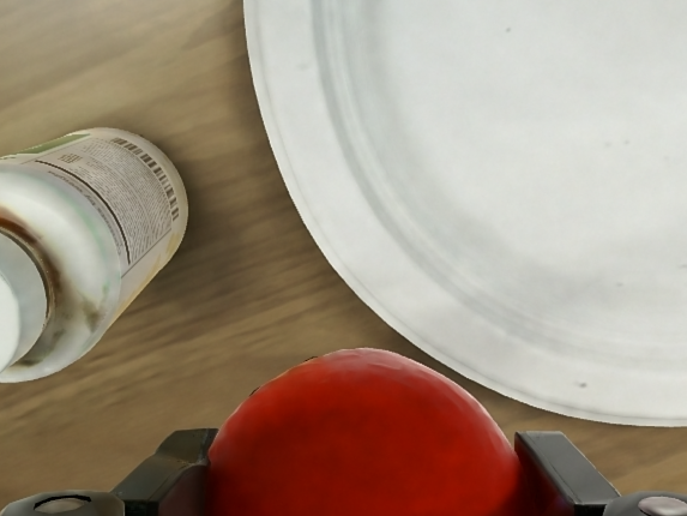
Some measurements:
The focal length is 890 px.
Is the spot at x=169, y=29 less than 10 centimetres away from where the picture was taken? no
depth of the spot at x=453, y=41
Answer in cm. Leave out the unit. 22.6
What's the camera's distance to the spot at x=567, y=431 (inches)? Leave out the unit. 10.0
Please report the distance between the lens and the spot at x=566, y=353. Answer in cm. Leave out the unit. 22.8
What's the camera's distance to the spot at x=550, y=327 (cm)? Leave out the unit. 23.1
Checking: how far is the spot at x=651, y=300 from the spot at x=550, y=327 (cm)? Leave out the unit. 3.2
